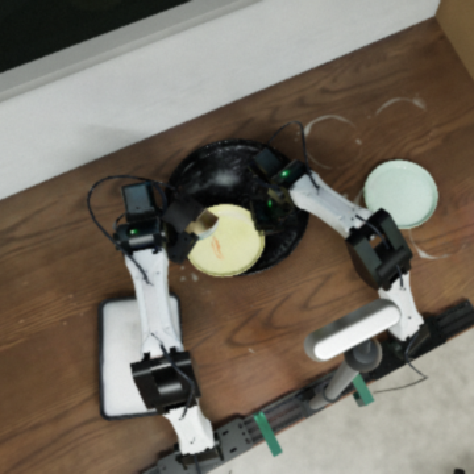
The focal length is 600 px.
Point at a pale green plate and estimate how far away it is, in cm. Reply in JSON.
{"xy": [390, 184], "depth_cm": 153.5}
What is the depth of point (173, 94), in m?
1.42
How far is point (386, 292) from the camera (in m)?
1.11
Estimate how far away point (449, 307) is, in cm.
145.7
